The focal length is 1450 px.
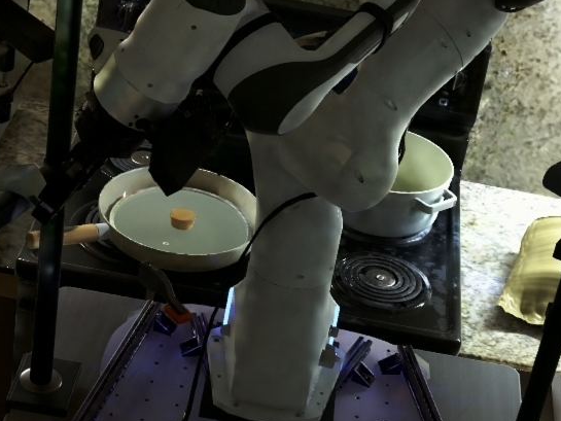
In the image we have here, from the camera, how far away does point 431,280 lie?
256.8 cm

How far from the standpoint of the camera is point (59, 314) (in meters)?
2.033

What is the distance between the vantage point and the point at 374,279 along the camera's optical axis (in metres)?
2.522

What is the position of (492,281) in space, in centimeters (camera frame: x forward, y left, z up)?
(270.7, -39.8, -13.3)

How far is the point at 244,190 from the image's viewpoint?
2608mm

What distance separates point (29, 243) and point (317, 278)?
69.4cm

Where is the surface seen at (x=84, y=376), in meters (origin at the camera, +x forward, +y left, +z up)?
(1.928, 0.259, -0.220)

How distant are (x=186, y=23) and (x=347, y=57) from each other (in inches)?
7.62

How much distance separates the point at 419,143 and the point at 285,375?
103.9 centimetres

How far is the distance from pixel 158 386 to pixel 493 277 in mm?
985

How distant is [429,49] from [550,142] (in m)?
1.259

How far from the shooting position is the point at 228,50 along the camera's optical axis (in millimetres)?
1514

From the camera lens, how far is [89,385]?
6.279ft

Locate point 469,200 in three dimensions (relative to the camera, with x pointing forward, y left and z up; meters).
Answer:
(2.951, -0.387, 0.021)

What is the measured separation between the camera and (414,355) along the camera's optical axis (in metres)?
2.030

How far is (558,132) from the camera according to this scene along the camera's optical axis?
293.7 cm

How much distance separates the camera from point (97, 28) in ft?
5.136

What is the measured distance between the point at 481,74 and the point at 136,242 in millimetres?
792
